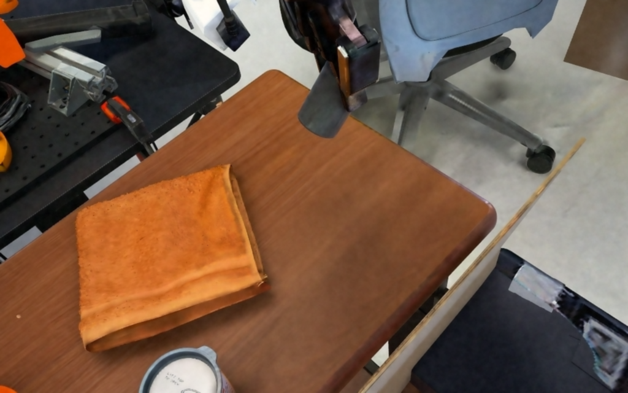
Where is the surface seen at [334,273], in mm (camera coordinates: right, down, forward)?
(20, 74, 535)

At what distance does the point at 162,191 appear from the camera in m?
0.585

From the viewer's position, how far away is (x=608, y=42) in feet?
5.232

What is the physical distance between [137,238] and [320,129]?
0.216 metres

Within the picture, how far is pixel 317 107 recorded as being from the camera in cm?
50.9

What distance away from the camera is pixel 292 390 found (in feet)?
1.555

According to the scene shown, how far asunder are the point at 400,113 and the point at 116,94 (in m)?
0.852

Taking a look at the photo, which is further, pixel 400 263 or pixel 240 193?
pixel 240 193

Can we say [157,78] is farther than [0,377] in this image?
Yes

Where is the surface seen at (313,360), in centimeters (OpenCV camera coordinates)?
(0.0, 14.3, 48.7)

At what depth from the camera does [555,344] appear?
54.6 centimetres

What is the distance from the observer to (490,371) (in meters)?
0.538

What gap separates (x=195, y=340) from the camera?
1.677 feet

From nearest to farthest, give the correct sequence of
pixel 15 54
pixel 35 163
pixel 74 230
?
pixel 74 230, pixel 35 163, pixel 15 54

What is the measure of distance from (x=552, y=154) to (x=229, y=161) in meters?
1.088

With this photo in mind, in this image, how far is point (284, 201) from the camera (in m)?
0.593

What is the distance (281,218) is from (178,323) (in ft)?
0.489
